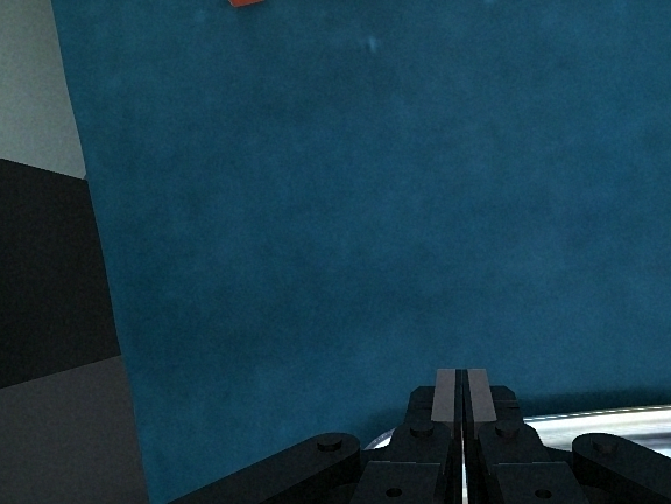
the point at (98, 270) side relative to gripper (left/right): left
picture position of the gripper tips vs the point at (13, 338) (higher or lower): lower
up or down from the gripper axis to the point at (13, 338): down
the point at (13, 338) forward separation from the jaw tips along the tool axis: 15.8 centimeters
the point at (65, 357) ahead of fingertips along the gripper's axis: 19.8 centimeters
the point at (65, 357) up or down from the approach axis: down
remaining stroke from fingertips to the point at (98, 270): 25.7 centimeters
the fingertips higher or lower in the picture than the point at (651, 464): higher
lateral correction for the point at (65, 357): left by 26.5 centimeters
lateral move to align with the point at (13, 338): left by 26.7 centimeters
